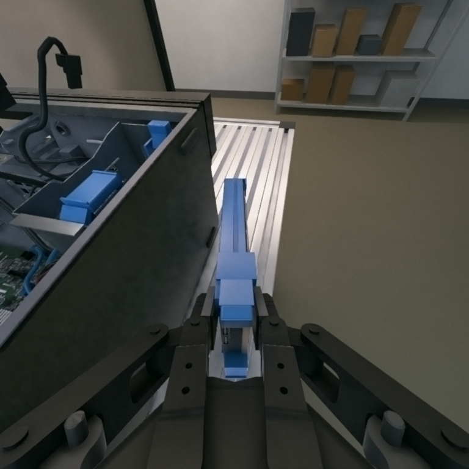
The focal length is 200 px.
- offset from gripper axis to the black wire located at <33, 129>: 15.4 cm left, 12.1 cm up
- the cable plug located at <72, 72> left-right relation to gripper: Left
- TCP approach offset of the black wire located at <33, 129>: 4.3 cm
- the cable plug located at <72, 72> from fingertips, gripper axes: 12.6 cm left, 16.5 cm up, 5.7 cm forward
